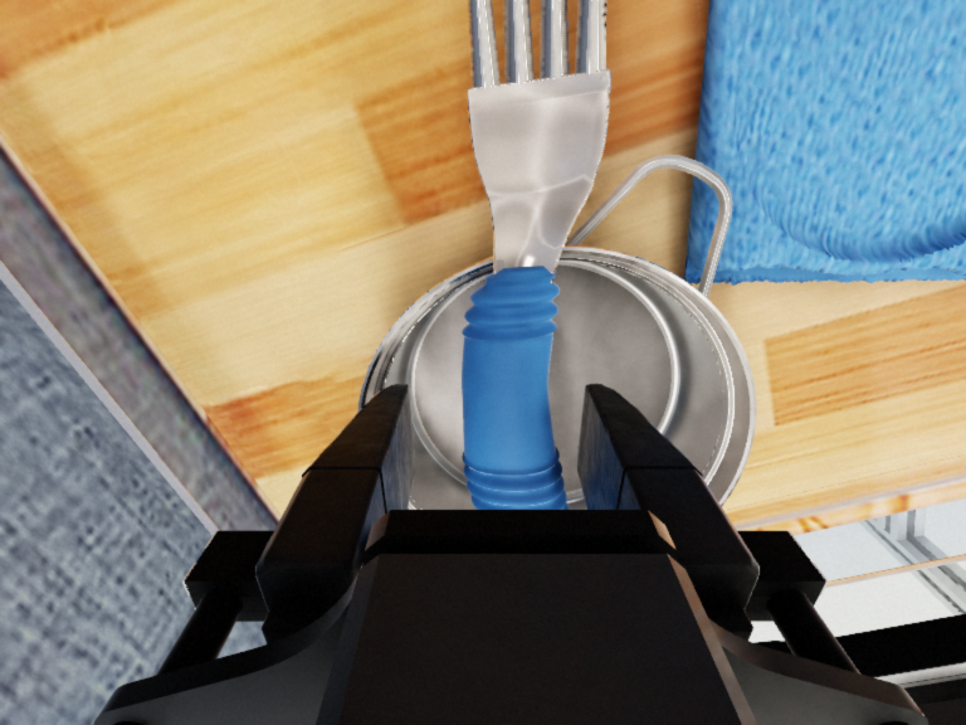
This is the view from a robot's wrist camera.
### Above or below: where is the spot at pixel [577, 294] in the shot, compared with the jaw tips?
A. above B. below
A.

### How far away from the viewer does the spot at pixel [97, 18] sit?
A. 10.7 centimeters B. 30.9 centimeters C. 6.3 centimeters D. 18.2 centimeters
A.

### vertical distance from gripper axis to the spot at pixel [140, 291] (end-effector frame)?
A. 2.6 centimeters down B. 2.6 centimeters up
B.

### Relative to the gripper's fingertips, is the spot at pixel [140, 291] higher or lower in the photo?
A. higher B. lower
A.

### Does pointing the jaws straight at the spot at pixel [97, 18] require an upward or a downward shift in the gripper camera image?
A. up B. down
A.

